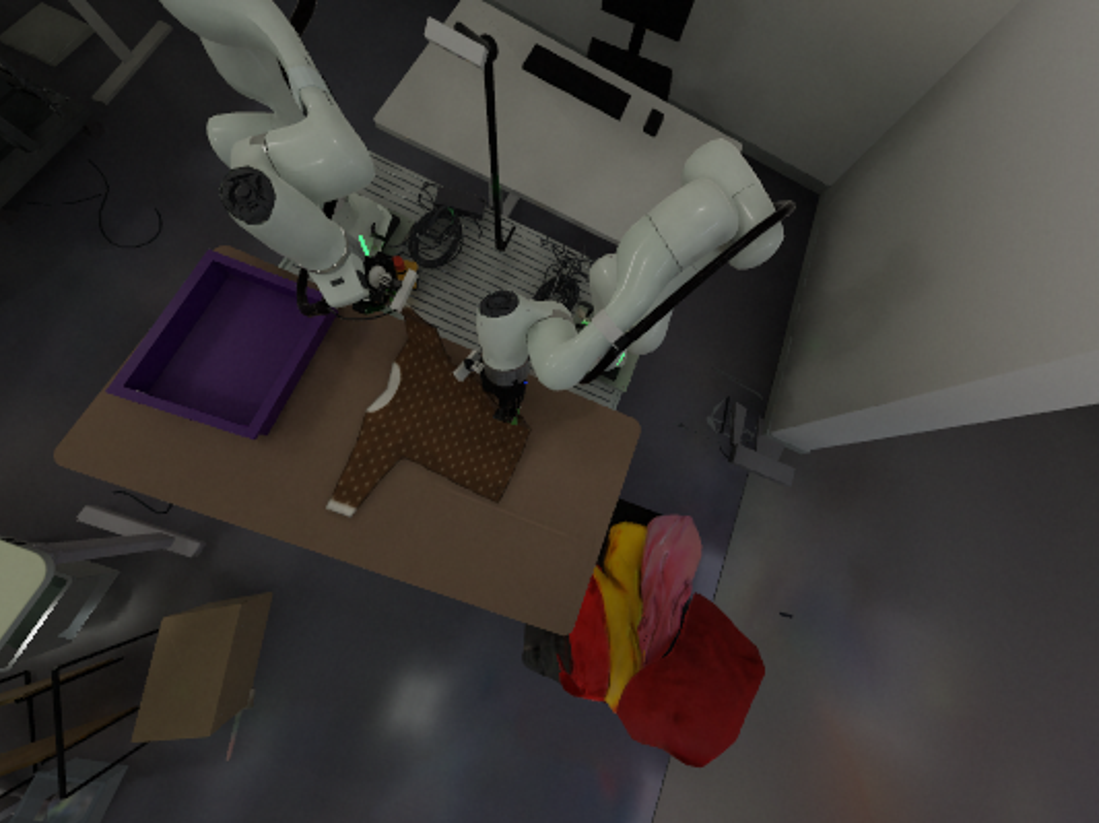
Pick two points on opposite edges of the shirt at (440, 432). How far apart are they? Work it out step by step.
True size ~ 39.6 cm
Edge pixels: (369, 406), (517, 462)
Size in pixels = sqrt((517 - 369)**2 + (462 - 406)**2) = 158 px
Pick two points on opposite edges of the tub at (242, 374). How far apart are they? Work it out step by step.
True size ~ 37.7 cm
Edge pixels: (183, 418), (268, 272)
Size in pixels = sqrt((268 - 183)**2 + (418 - 272)**2) = 169 px
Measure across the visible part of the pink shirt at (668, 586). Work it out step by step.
True size ~ 48.1 cm
Edge pixels: (665, 653), (673, 515)
Size in pixels = sqrt((673 - 665)**2 + (653 - 515)**2) = 138 px
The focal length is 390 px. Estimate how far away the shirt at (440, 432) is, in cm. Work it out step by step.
Depth = focal length * true size / size in pixels = 390 * 39.6 / 158 = 97.7 cm
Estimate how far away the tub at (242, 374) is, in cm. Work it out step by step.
Depth = focal length * true size / size in pixels = 390 * 37.7 / 169 = 87.0 cm
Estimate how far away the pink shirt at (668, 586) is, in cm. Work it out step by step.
Depth = focal length * true size / size in pixels = 390 * 48.1 / 138 = 135.9 cm
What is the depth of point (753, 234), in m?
0.595
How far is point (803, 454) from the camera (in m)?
2.246
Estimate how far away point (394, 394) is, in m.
0.993
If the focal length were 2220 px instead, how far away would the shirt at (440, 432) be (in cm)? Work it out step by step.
Depth = focal length * true size / size in pixels = 2220 * 39.6 / 158 = 556.4 cm
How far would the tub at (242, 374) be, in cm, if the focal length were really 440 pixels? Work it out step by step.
Depth = focal length * true size / size in pixels = 440 * 37.7 / 169 = 98.2 cm
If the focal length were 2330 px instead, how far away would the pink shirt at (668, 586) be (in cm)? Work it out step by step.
Depth = focal length * true size / size in pixels = 2330 * 48.1 / 138 = 812.1 cm
